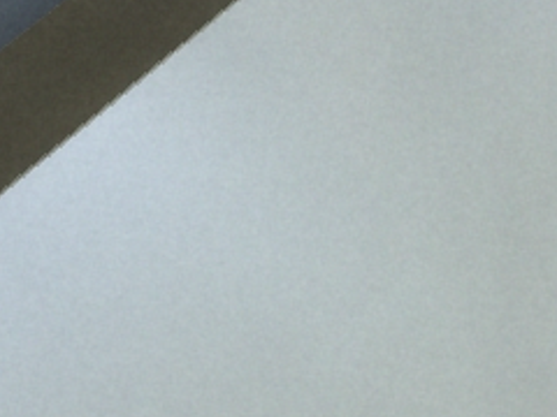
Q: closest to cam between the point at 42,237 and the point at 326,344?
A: point at 42,237
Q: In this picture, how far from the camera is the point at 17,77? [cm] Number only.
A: 20
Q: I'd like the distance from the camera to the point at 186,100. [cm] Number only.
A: 21
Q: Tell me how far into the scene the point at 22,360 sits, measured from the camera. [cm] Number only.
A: 21
